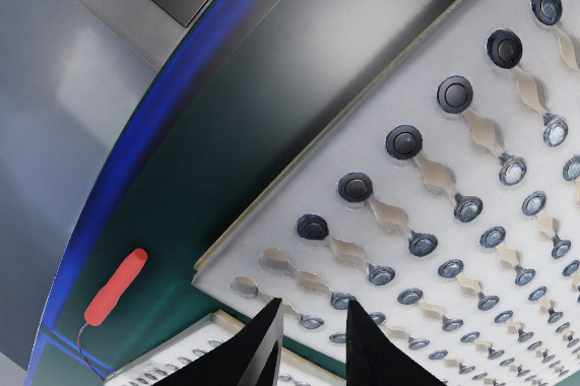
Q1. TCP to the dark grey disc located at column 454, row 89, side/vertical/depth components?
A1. 1.6 inches right; 3.0 inches up; 0.4 inches forward.

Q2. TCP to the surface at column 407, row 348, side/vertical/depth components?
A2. 2.0 inches right; 2.4 inches down; 1.4 inches forward.

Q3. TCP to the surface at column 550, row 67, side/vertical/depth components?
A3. 3.0 inches right; 3.5 inches up; 0.3 inches forward.

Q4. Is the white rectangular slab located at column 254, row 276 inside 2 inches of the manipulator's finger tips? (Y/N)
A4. Y.

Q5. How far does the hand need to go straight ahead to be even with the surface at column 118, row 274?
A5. Approx. 1.6 inches.

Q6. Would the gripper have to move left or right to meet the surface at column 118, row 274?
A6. Left.

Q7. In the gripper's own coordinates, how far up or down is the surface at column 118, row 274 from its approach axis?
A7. 1.0 inches down.

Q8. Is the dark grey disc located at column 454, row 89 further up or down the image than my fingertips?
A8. Up.

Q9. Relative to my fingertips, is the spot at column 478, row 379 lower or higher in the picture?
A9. Lower.

